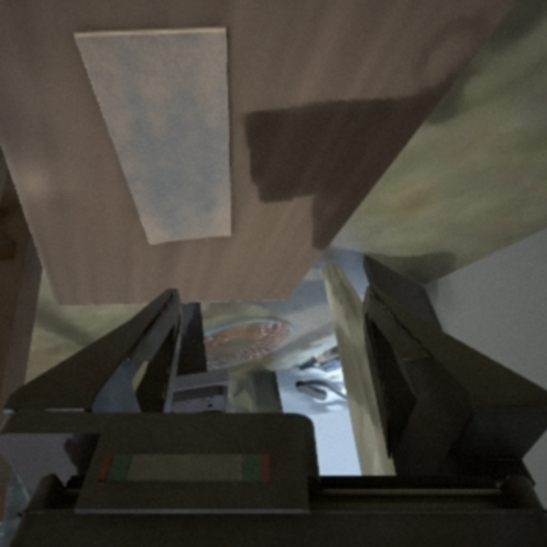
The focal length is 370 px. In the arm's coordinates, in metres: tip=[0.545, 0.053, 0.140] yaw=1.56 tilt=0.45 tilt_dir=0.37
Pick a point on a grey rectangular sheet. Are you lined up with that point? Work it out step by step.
Grey rectangular sheet: pixel (149, 70)
Where the gripper would land: (237, 131)
Error right in the image ~ -0.038 m
Error up in the image ~ 0.045 m
Image right, in the arm's axes = (cos(yaw), sin(yaw)) = (cos(1.56), sin(1.56)) = (0.011, 1.000)
Image up, in the arm's axes = (-sin(yaw), cos(yaw)) = (-1.000, 0.011)
Move = error right * image right + error up * image up = -0.038 * (0.011, 1.000) + 0.045 * (-1.000, 0.011) = (-0.045, -0.038) m
Target = tip + move = (0.545, 0.053) + (-0.045, -0.038) = (0.500, 0.015) m
Distance to move = sqrt((-0.045)**2 + (-0.038)**2) = 0.059 m
Lined up (within 0.02 m)? 0.059 >= 0.02, so no
